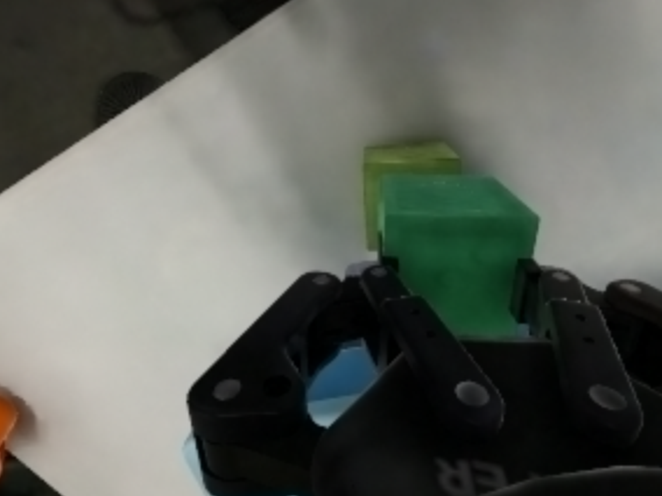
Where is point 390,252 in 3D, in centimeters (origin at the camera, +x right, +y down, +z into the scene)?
(2.3, 0.1, 13.8)

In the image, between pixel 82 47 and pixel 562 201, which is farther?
pixel 82 47

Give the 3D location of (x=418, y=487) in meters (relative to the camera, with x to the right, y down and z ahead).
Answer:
(0.015, 0.039, 0.063)

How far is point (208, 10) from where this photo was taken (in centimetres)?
89.1

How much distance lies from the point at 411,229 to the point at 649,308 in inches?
2.84

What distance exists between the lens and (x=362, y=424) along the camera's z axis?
7.4cm

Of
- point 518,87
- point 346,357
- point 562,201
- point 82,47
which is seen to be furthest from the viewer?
point 82,47

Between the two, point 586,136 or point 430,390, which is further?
point 586,136

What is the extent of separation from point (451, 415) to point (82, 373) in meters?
0.401

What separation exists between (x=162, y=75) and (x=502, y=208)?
41.00 inches

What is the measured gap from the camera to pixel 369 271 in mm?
124

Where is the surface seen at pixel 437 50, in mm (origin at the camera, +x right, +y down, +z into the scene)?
(68, -123, 228)

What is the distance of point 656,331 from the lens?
0.108 meters

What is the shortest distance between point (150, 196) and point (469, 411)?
0.922ft

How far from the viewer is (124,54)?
0.955 m

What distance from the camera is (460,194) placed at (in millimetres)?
149

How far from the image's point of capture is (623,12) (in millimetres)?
207

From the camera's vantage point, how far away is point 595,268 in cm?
27.6

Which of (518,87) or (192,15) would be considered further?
(192,15)

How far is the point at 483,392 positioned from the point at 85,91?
1212 millimetres

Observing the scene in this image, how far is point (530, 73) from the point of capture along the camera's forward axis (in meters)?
0.226

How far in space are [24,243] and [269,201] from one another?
0.660ft

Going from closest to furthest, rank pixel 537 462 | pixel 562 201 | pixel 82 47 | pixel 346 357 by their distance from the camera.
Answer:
1. pixel 537 462
2. pixel 562 201
3. pixel 346 357
4. pixel 82 47
